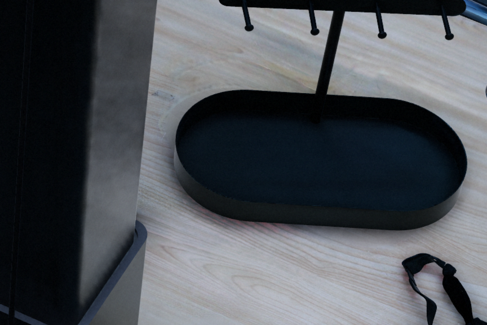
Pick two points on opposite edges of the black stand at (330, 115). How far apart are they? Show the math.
Real size: about 26.3 cm
Edge pixels: (183, 115), (436, 115)
Apparent size = 436 - 183 = 253 px
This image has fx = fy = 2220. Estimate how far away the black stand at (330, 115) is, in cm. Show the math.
Distance = focal length * real size / apparent size = 2220 * 26.3 / 253 = 230.8 cm
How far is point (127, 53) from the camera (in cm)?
163.5
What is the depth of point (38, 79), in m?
1.596
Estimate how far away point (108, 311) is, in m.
1.838
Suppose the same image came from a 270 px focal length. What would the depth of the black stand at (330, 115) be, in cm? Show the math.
Distance = focal length * real size / apparent size = 270 * 26.3 / 253 = 28.1 cm
